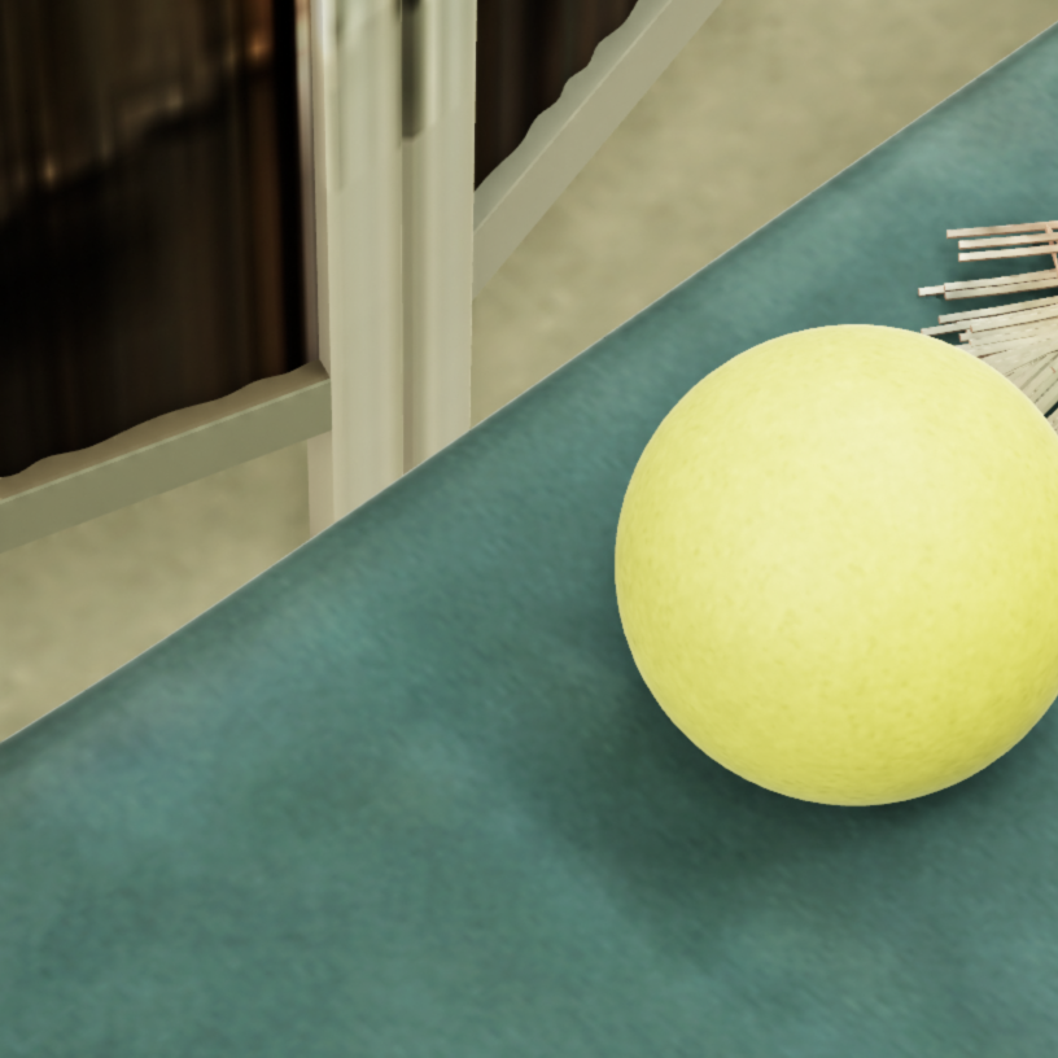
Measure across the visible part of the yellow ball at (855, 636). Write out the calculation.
Actual span ≈ 5.2 cm
Endpoints: (855, 324), (855, 805)
Apparent span = 805 − 324 = 481 px
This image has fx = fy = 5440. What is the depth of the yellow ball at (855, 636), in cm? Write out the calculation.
Distance = focal length × actual span / apparent span = 5440 × 5.2 / 481 = 58.8 cm
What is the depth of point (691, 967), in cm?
59.9
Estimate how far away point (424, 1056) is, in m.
0.59
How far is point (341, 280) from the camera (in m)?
1.41
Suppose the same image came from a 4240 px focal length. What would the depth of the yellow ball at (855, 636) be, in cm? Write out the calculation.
Distance = focal length × actual span / apparent span = 4240 × 5.2 / 481 = 45.8 cm
